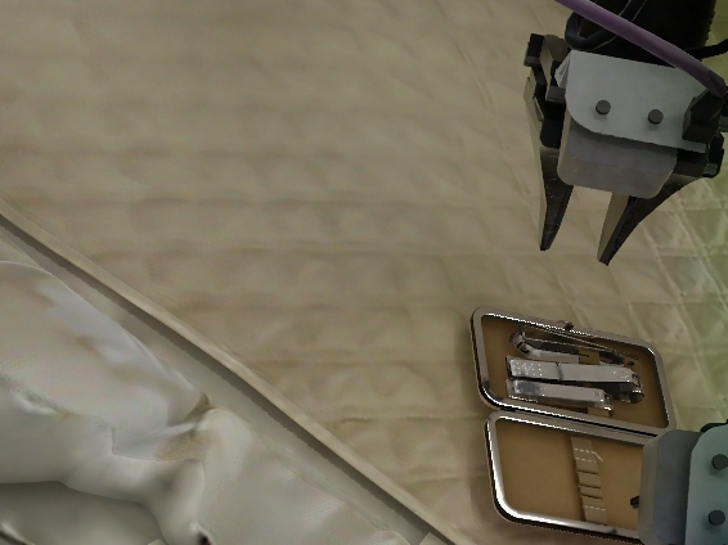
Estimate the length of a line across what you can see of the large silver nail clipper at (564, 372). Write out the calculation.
Physical size: about 7.2 cm
Endpoints: (505, 361), (643, 388)
Apparent size = sqrt((643 - 505)^2 + (388 - 361)^2) = 141 px
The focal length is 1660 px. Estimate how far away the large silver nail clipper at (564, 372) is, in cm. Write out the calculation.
Distance = focal length * physical size / apparent size = 1660 * 7.2 / 141 = 84.8 cm
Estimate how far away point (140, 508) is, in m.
0.714
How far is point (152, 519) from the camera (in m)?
0.713
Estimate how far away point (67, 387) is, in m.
0.681
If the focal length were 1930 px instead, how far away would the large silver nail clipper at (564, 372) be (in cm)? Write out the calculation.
Distance = focal length * physical size / apparent size = 1930 * 7.2 / 141 = 98.6 cm
